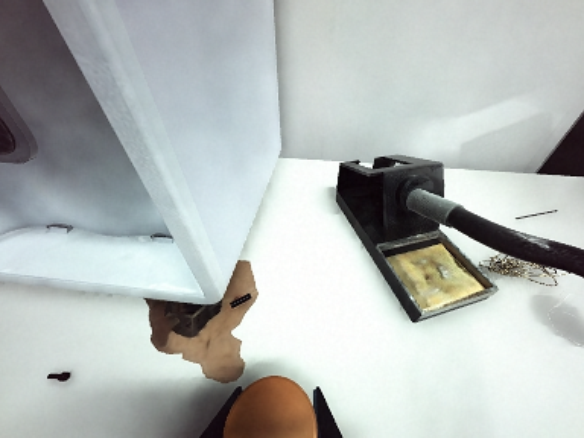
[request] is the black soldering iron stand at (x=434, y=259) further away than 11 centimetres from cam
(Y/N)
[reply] Y
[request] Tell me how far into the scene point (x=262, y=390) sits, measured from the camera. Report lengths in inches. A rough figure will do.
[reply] 4
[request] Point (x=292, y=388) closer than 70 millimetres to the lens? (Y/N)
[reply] N
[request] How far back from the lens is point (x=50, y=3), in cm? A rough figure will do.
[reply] 7
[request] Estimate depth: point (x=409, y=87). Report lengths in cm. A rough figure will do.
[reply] 27
